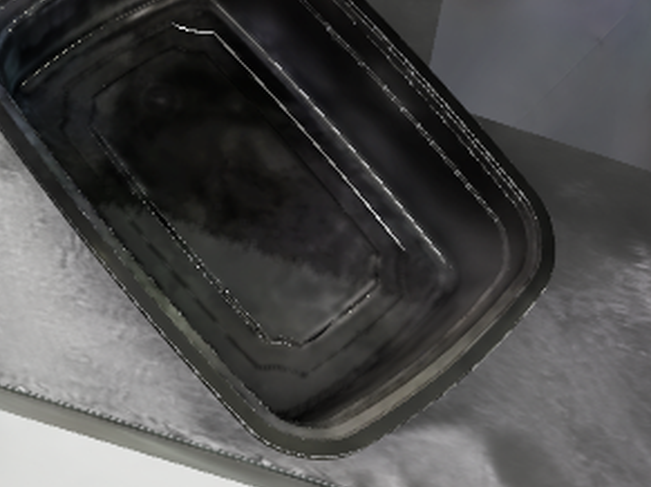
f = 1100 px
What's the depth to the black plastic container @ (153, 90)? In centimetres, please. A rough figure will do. 46 cm
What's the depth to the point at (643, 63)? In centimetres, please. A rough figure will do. 92 cm
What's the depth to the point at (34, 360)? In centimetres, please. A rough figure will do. 41 cm
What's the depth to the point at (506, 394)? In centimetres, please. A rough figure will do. 46 cm
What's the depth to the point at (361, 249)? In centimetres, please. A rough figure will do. 46 cm
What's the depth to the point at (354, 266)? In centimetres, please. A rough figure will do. 46 cm
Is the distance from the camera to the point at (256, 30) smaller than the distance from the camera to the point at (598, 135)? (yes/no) yes
